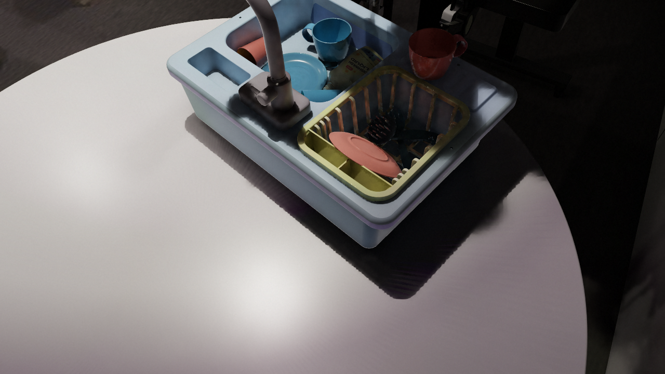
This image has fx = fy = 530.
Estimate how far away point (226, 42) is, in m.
0.741
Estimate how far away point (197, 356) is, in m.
0.573
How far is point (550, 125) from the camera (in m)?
2.147
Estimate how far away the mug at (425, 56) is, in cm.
64.0
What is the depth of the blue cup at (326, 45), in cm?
77.7
